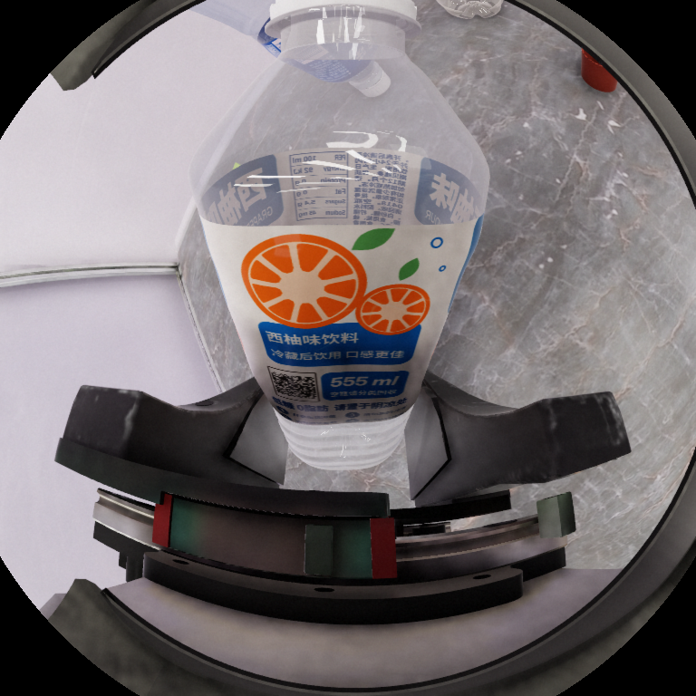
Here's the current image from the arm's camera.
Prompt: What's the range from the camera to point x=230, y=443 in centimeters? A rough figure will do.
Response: 7 cm

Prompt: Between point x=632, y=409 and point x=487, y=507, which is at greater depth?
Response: point x=632, y=409

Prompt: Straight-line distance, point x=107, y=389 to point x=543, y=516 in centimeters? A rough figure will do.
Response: 7 cm

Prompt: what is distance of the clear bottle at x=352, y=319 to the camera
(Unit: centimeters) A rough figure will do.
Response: 5 cm

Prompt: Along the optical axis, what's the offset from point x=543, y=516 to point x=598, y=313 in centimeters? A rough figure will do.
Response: 9 cm

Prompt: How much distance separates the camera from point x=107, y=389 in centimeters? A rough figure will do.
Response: 4 cm

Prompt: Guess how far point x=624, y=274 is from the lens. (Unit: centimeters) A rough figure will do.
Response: 11 cm

